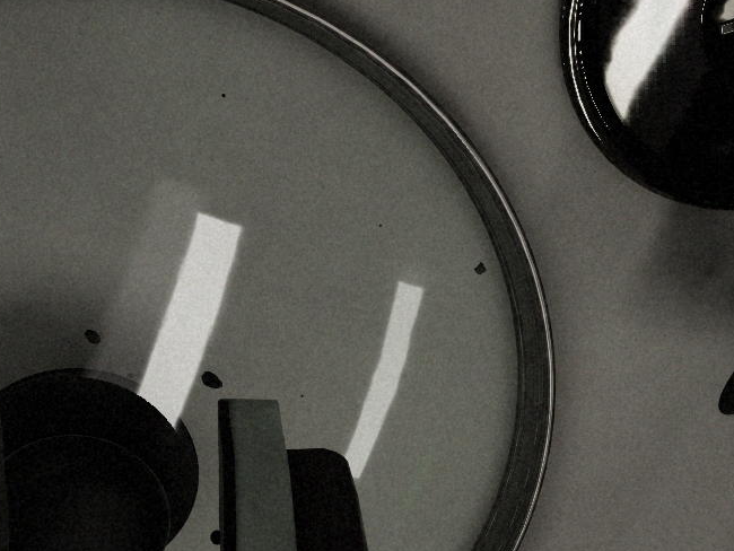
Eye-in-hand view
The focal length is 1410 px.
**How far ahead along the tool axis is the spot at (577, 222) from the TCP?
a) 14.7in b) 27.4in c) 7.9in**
c) 7.9in

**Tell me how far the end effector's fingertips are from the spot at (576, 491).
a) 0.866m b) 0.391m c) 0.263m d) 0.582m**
c) 0.263m

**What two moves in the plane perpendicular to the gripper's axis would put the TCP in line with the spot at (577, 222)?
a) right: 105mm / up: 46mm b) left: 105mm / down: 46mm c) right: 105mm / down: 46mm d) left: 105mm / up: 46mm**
c) right: 105mm / down: 46mm

